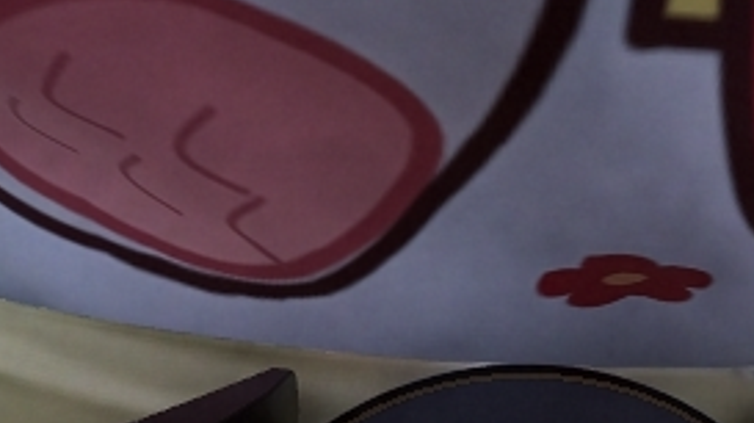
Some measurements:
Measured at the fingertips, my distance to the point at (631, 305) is 3.6 cm.
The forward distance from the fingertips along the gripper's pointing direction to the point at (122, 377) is 0.8 cm.
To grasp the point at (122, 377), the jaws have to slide left.
